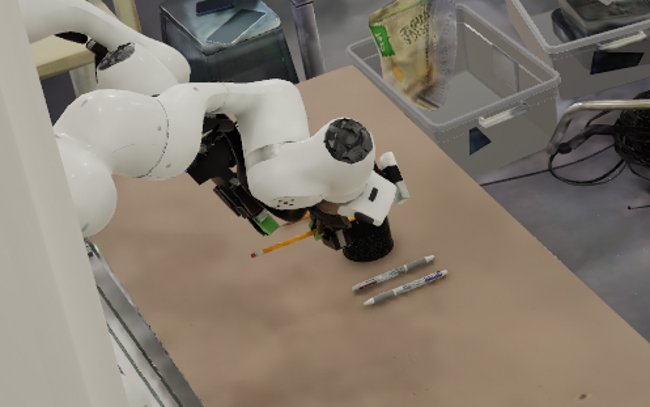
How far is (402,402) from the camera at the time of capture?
3376mm

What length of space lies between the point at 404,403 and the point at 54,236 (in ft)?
5.722

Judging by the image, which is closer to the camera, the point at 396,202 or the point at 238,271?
the point at 396,202

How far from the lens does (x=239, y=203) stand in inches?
137.32

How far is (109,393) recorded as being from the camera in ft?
5.581

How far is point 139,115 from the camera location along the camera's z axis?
9.928 feet

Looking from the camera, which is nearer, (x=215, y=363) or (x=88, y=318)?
(x=88, y=318)

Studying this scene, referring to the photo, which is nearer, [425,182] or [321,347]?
[321,347]

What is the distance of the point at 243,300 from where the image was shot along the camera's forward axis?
3671 mm

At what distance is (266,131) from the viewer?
10.641 feet

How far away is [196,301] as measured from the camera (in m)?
3.691

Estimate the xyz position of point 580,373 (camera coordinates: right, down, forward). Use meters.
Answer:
(0.368, 0.245, 3.361)

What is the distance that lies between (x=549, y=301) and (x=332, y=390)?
365 mm

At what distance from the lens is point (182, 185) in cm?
400.2

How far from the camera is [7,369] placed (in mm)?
1789

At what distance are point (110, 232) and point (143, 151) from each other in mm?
895

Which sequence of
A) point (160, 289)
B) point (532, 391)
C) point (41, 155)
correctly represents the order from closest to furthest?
1. point (41, 155)
2. point (532, 391)
3. point (160, 289)

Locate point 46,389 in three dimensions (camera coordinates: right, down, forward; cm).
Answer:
(-21.6, 14.4, 181.1)

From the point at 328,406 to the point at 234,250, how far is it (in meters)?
0.480

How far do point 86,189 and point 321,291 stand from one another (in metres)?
0.800

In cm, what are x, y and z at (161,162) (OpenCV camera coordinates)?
(-21.4, -5.3, 306.4)

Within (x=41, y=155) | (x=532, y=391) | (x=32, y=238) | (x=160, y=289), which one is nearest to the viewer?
(x=41, y=155)

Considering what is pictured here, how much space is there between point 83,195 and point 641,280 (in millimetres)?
2394
